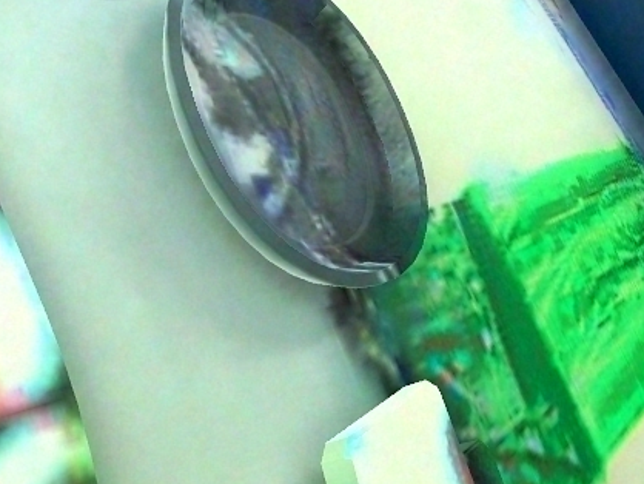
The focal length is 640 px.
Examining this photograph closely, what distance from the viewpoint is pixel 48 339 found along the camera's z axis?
0.055 m

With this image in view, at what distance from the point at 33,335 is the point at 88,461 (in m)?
0.011

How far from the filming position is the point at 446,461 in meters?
0.081

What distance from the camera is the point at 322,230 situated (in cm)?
9.6

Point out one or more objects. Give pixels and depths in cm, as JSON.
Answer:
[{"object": "shallow round grey shell", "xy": [304, 168], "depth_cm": 9.9}]

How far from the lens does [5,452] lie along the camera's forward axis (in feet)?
0.163

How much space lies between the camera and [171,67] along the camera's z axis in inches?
3.18

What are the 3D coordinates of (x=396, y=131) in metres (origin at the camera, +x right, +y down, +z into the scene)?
(0.013, -0.019, 0.110)

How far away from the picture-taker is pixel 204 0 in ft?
0.313

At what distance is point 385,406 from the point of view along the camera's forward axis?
0.080m

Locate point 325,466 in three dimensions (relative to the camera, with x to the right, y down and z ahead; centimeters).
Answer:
(0.0, 2.4, 7.4)

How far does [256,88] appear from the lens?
98 millimetres
